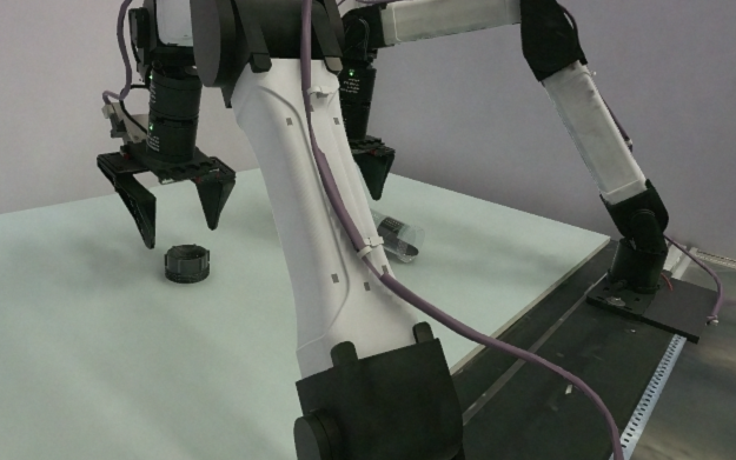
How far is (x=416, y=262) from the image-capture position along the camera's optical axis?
811 millimetres

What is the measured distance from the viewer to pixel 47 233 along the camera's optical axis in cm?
76.1

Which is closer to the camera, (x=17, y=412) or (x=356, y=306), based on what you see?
(x=356, y=306)

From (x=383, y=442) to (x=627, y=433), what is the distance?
0.33 meters

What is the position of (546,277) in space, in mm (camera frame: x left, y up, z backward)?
(-266, -70, -816)

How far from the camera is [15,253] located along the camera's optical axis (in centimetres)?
69.2

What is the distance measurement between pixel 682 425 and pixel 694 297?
0.32 meters

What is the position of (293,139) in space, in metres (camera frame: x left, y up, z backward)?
(0.045, 0.055, -0.321)

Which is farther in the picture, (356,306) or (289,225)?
(289,225)

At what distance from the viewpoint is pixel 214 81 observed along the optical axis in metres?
0.34

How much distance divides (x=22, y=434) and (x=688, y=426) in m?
0.59

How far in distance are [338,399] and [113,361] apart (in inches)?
12.96

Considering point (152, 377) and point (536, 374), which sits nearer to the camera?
point (152, 377)

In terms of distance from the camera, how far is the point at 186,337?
56.1 cm

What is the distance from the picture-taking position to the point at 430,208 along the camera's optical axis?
1.07 metres

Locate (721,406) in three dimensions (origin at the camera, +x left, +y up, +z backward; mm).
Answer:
(-354, -177, -563)

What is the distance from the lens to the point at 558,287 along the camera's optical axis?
2.722ft

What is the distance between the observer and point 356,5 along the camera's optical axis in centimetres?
130.8

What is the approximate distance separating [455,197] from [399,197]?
0.13m

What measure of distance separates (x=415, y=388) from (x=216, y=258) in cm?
52.0

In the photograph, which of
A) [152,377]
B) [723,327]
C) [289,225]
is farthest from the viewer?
[723,327]

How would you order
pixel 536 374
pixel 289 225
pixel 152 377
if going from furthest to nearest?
pixel 536 374
pixel 152 377
pixel 289 225

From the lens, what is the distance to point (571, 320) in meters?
0.69
